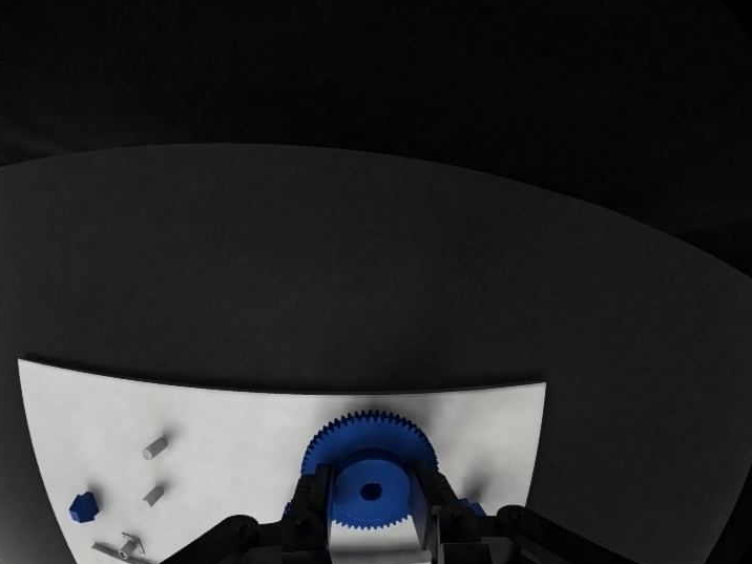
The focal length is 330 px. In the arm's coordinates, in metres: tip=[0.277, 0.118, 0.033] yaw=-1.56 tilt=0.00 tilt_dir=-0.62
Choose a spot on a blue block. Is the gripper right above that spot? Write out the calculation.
Blue block: pixel (78, 508)
Spot straight below the gripper: (366, 447)
Gap right in the image ~ -0.204 m
Gap up in the image ~ -0.073 m
Image right, in the arm's axes = (cos(yaw), sin(yaw)) = (cos(-1.56), sin(-1.56)) = (0.011, -1.000)
Image up, in the arm's axes = (-sin(yaw), cos(yaw)) = (1.000, 0.011)
Move = gap right * image right + gap up * image up = -0.204 * (0.011, -1.000) + (-0.073) * (1.000, 0.011) = (-0.075, 0.203) m
Target = tip + move = (0.277, 0.118) + (-0.075, 0.203) = (0.202, 0.321) m
Distance to move = sqrt((-0.075)**2 + 0.203**2) = 0.216 m
Lined up (within 0.02 m)? 0.216 >= 0.02, so no
